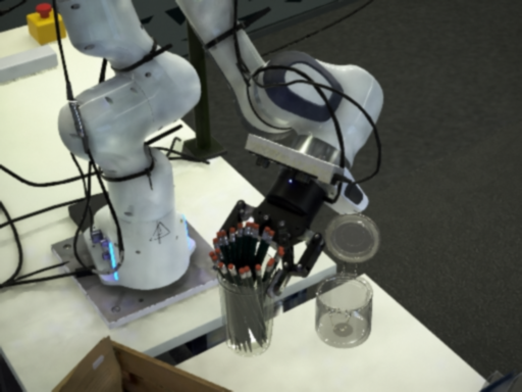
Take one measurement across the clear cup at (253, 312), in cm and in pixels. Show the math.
Real size: about 7.0 cm
Edge pixels: (222, 314), (274, 311)
Apparent size = sqrt((274 - 222)^2 + (314 - 311)^2) = 52 px
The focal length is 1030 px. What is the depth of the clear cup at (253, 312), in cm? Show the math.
Depth = focal length * real size / apparent size = 1030 * 7.0 / 52 = 138.7 cm
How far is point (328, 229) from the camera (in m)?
1.760
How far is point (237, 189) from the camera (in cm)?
207.2
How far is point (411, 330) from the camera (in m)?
1.765
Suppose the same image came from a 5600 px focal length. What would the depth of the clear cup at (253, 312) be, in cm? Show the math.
Depth = focal length * real size / apparent size = 5600 * 7.0 / 52 = 753.8 cm
